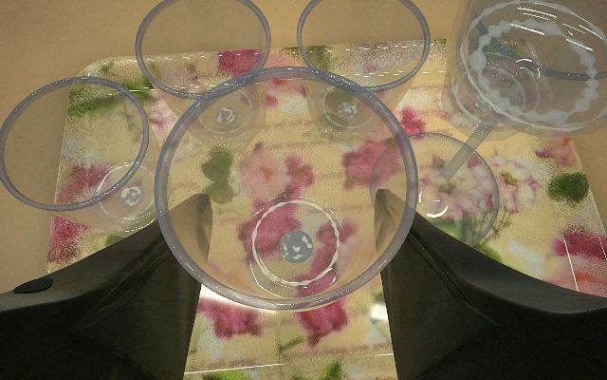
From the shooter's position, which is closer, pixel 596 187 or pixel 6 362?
pixel 6 362

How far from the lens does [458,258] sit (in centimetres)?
8.6

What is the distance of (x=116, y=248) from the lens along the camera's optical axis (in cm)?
9.4

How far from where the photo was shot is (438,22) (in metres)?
0.301

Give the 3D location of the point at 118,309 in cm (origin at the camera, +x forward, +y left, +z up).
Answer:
(7.4, 3.3, -2.1)

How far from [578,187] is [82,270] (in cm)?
25.4

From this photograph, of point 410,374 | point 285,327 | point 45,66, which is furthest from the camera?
point 45,66

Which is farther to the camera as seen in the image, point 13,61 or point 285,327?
point 13,61

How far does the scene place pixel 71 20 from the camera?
11.75 inches

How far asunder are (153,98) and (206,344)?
0.156 metres

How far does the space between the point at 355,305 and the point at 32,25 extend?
29.0 centimetres

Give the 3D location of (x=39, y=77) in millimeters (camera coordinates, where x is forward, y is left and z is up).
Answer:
(281, 176, 75)

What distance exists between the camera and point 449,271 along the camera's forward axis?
0.266 ft

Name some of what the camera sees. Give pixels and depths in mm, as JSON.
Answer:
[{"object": "clear drinking glass", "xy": [296, 159], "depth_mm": 148}]

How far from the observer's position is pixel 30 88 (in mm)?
278

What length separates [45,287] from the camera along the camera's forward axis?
72 millimetres

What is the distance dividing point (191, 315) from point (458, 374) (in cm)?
8.0

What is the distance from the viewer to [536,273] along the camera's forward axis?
23.3 cm
